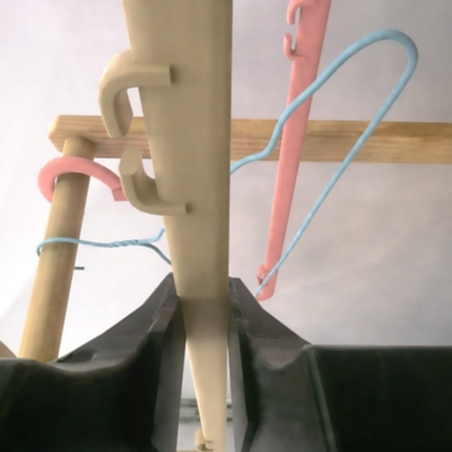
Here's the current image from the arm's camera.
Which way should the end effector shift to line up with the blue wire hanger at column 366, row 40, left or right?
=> Right.
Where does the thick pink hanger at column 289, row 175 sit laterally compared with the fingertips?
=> Right 6.4 cm.
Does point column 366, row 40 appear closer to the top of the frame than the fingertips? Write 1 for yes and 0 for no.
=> 1.
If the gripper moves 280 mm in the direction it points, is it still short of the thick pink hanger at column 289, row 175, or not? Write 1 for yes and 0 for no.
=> 0
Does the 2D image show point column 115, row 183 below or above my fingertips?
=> Above.
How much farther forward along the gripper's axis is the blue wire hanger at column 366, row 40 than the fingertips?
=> Approx. 5.8 cm.
